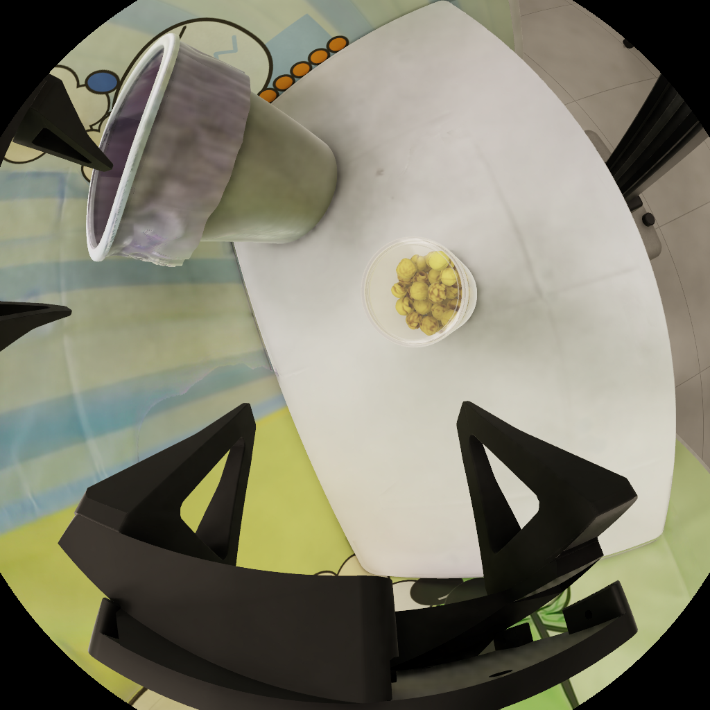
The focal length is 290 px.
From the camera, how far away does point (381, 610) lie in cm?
3.1

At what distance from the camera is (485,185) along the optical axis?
0.286 m

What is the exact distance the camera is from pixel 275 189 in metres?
0.288

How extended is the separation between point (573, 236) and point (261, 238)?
16.08 inches

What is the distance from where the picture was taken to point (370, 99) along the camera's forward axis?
32.1 cm

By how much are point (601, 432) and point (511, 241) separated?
0.887ft

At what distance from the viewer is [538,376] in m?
0.301

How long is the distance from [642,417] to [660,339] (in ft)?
0.335

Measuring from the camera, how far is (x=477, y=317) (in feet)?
1.073

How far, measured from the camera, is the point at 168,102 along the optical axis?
0.406 feet

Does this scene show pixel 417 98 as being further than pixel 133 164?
Yes

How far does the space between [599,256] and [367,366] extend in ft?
1.144

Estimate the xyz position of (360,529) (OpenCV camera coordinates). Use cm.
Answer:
(1.1, 33.8, 48.6)

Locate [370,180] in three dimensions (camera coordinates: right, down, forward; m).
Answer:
(0.022, -0.247, 0.355)

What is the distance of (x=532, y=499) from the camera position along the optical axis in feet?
1.057

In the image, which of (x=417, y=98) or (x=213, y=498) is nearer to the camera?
(x=213, y=498)

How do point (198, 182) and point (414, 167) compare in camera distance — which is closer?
point (198, 182)

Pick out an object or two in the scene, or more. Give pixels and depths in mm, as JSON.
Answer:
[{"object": "clear plastic container", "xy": [401, 302], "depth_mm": 248}, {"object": "white ring", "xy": [94, 252], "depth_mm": 198}]
